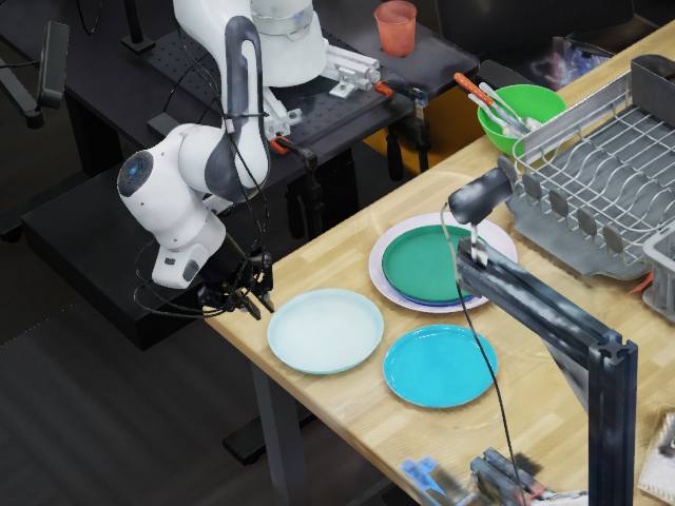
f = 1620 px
I need to know which of the bright blue plate @ (x=456, y=372) and the silver serving spoon @ (x=508, y=131) is farther from the camera.

The silver serving spoon

Which would the camera see as farther away: the red container @ (x=389, y=24) or the light turquoise plate @ (x=312, y=326)?

The red container

Estimate the camera's range to the knife @ (x=467, y=83). Report lengths in metres.

2.90 m

The spot at (x=307, y=61) and the spot at (x=266, y=279): which one is nearer to the camera?

The spot at (x=266, y=279)

Compute the depth difference, the spot at (x=90, y=259) minus the spot at (x=242, y=254). Report lengths in metres.

1.28 m

